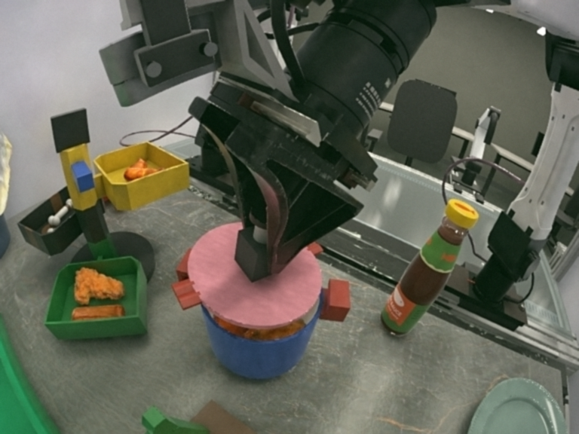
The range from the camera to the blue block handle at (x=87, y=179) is 7.6 inches.
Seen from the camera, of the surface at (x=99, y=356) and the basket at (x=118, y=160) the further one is the basket at (x=118, y=160).
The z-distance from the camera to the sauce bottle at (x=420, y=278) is 9.3 inches.
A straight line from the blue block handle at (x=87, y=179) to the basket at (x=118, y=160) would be 5.7 inches long.
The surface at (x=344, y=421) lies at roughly 7.7 inches from the camera.
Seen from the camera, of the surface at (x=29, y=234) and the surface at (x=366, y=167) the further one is the surface at (x=29, y=234).
